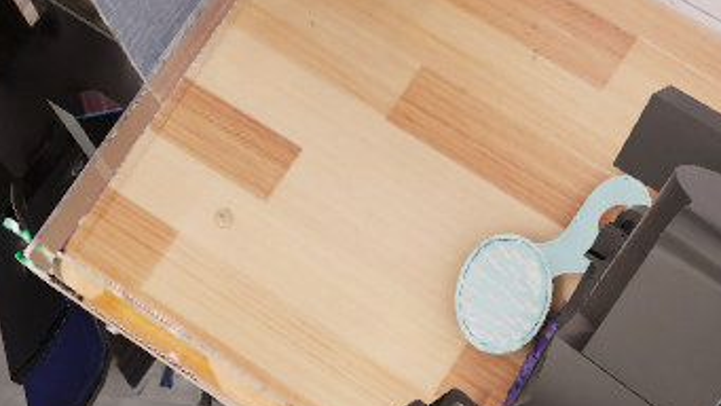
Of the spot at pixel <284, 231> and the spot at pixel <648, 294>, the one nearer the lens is the spot at pixel <648, 294>.
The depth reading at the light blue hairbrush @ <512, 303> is 728 millimeters.
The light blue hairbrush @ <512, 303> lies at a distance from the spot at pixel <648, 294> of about 294 millimeters.
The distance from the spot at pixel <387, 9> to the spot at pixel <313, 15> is 34 millimeters.
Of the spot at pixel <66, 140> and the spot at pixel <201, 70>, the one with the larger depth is the spot at pixel <66, 140>.
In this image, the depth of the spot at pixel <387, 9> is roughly 788 millimeters.
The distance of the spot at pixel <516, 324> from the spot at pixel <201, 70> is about 187 millimeters.
